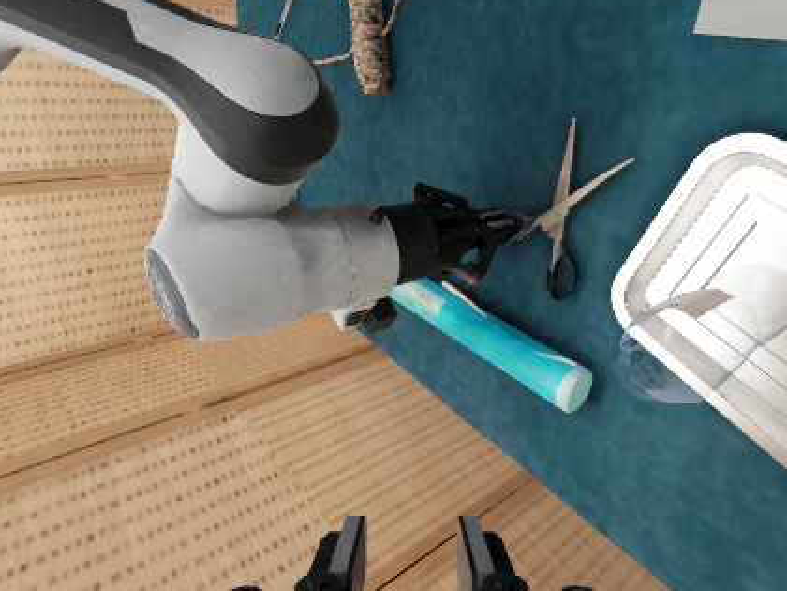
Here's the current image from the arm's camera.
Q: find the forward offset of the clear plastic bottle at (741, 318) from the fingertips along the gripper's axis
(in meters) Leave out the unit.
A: 0.119
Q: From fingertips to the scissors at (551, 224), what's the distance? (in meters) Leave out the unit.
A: 0.381
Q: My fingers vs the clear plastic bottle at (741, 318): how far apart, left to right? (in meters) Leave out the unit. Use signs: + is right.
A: 0.191
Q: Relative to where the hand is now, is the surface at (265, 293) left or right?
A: left
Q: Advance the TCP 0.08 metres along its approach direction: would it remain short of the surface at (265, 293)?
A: Yes
